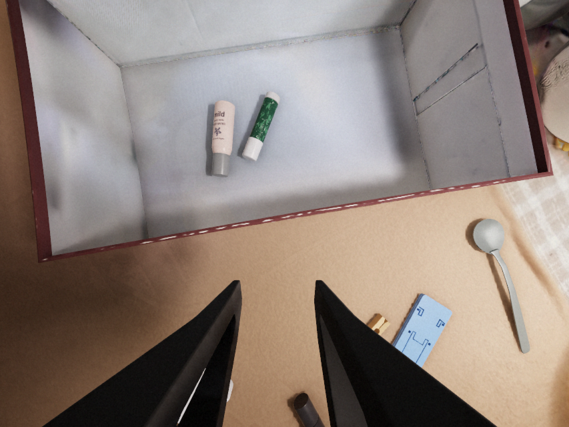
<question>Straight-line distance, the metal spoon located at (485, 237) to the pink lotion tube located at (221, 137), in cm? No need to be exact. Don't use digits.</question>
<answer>thirty centimetres</answer>
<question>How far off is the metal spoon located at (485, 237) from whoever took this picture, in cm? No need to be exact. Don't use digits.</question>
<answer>twenty-four centimetres</answer>
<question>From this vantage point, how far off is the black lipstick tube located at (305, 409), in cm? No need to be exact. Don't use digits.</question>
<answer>twenty-two centimetres</answer>
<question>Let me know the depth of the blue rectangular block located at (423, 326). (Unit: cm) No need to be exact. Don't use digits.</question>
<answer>twenty-three centimetres</answer>
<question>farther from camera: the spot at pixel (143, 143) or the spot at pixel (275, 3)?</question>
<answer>the spot at pixel (143, 143)</answer>
